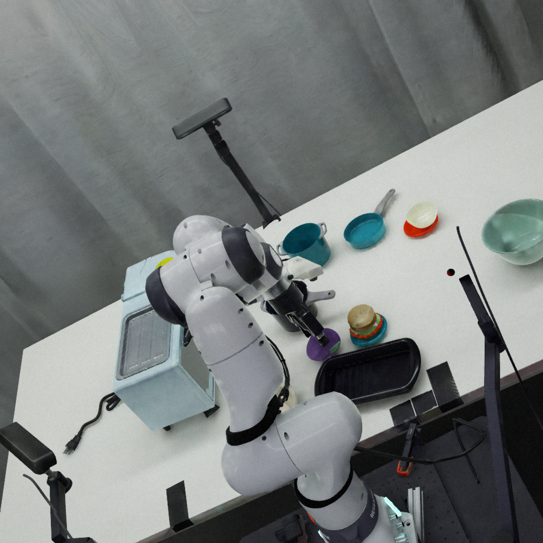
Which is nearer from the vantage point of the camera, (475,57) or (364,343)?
(364,343)

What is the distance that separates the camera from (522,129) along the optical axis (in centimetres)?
238.1

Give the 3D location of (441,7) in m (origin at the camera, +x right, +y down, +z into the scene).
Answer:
(0.468, -0.727, 2.478)

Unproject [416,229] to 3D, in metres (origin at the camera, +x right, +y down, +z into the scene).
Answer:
(0.372, -0.108, 2.307)

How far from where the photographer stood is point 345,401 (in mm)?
1498

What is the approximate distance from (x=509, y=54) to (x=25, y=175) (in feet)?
4.85

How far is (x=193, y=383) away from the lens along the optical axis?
211.9 centimetres

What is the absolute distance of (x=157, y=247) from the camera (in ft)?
9.62

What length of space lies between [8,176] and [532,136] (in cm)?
151.7

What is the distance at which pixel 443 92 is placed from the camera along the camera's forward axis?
2652 millimetres

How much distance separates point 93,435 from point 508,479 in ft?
4.33

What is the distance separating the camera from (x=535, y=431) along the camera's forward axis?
8.686 feet

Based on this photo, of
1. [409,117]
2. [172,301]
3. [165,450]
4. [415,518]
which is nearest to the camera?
[172,301]

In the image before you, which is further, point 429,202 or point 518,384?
point 518,384

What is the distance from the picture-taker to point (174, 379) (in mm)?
2107

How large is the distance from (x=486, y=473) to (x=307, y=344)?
555 mm

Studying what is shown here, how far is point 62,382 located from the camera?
2.61 meters
